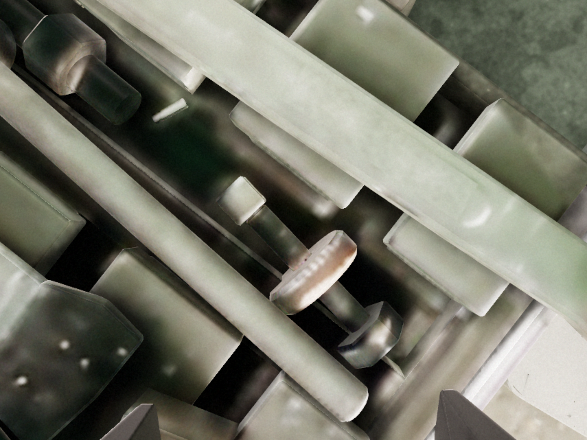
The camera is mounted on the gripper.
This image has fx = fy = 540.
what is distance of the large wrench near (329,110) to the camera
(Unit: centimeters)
The large wrench near (329,110) sits about 15.2 centimeters away.

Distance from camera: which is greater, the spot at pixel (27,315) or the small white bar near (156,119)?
The small white bar near (156,119) sits farther back.

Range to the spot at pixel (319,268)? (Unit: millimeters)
Estimated at 161 millimeters.

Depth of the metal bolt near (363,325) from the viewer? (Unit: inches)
I'd say 6.9 inches.

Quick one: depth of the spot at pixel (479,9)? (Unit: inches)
Depth: 8.1 inches.

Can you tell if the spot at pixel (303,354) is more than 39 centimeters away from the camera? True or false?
false

